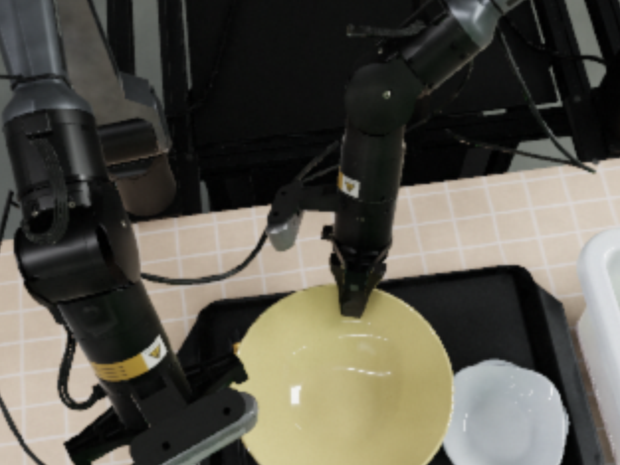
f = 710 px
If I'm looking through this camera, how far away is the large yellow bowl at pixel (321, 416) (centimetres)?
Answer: ~72.5 cm.
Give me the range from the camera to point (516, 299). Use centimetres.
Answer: ~80.2 cm.
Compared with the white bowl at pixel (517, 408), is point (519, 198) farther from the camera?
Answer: Yes.
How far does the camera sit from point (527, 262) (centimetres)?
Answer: ~82.7 cm.
